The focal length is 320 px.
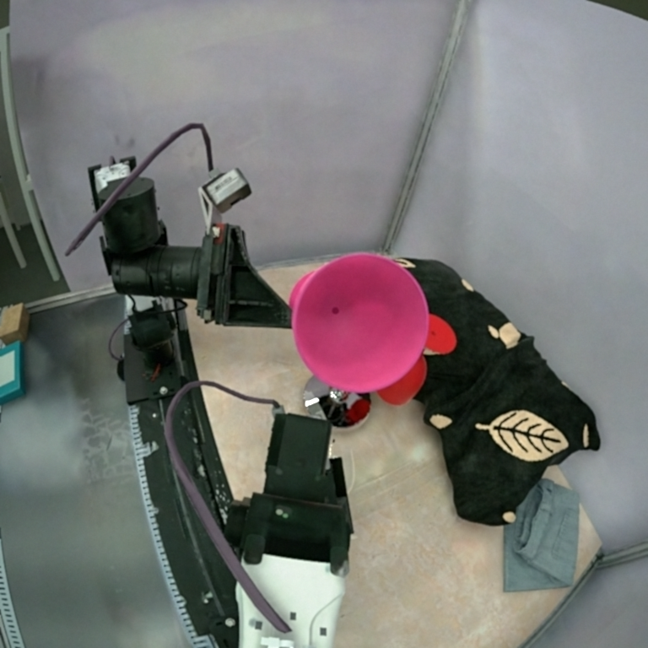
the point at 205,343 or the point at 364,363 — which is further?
the point at 205,343

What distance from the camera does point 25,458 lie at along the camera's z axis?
15.78 inches

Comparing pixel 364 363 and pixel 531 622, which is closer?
pixel 364 363

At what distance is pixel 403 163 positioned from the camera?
87.1 centimetres

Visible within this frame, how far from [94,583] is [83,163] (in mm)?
821

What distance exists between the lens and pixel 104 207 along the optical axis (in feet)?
0.632

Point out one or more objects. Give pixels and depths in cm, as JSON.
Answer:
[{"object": "pink wine glass", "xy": [368, 332], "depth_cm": 26.4}]

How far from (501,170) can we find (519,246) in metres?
0.190

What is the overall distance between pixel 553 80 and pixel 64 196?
1114 mm

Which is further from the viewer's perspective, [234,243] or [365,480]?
[365,480]

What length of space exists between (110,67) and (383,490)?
38.51 inches

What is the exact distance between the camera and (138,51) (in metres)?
0.387

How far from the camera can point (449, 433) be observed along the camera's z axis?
0.531 meters

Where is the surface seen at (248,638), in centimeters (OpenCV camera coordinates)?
(-3.7, 15.5, 10.1)

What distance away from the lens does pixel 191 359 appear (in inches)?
25.61

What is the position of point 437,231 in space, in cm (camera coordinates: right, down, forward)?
(33.9, -27.6, 88.9)

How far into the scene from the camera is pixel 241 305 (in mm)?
323

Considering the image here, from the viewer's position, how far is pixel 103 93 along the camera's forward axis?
41.6 centimetres
